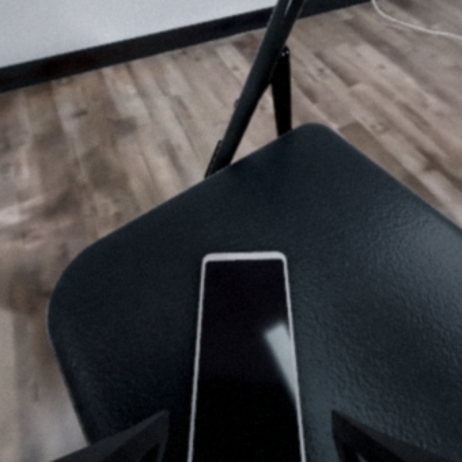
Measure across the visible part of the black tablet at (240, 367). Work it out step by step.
Real span ≈ 7.8 cm
Edge pixels: (194, 367), (295, 367)
Span in pixels = 295 - 194 = 101 px
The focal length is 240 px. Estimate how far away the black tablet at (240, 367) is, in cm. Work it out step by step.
Depth = focal length · real span / span in pixels = 240 · 7.8 / 101 = 18.5 cm
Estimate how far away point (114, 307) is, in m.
0.205
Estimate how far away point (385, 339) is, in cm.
20.2
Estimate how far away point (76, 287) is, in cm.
21.3
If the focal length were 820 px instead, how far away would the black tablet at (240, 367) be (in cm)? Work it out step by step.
Depth = focal length · real span / span in pixels = 820 · 7.8 / 101 = 63.3 cm
